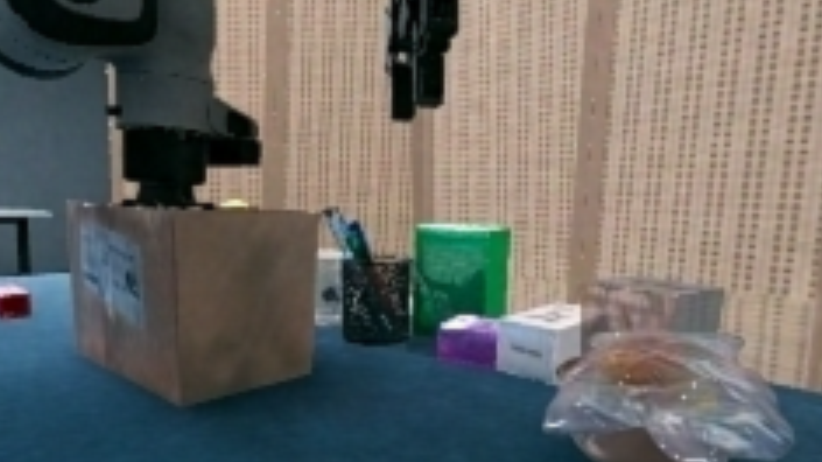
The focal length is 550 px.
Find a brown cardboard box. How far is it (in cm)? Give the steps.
Position in the image: (211, 302)
Edge pixels: (186, 405), (194, 207)
Apparent size = sqrt((194 - 186)**2 + (405 - 207)**2) = 198 px
Actual size ~ 15.4 cm
Distance from the camera = focal length * actual size / apparent size = 550 * 15.4 / 198 = 42.8 cm
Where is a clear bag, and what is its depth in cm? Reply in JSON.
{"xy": [711, 411], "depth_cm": 26.7}
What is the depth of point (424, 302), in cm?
67.6
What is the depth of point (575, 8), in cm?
127.2
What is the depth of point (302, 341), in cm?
50.7
